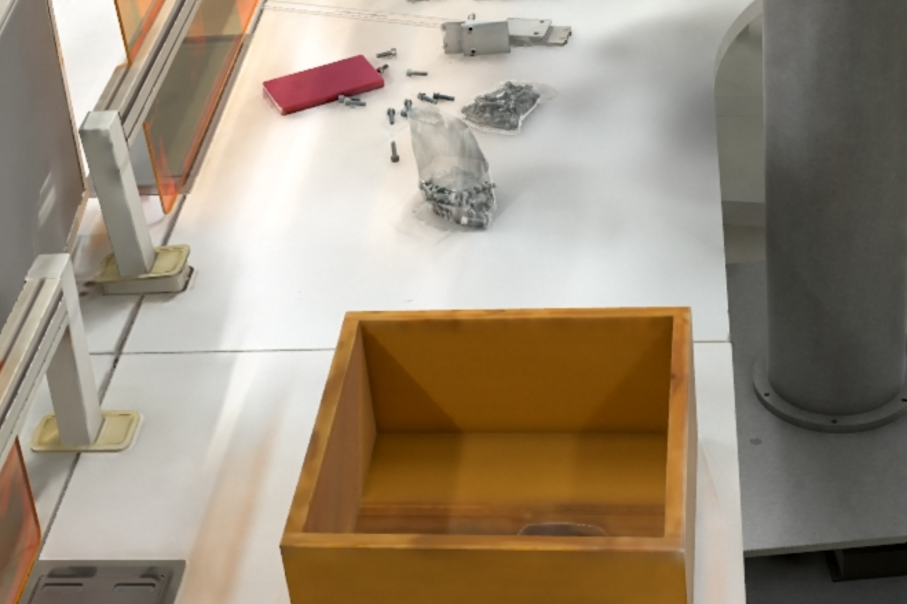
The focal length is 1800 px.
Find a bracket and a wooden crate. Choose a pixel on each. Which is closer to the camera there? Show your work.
Bracket: pixel (534, 29), depth: about 228.8 cm
Wooden crate: pixel (617, 396), depth: about 157.4 cm
Comparison: 157.4 < 228.8
Closer to the camera: wooden crate
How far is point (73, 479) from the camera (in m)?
1.658
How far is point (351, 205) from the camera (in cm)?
200.8
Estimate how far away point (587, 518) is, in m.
1.507
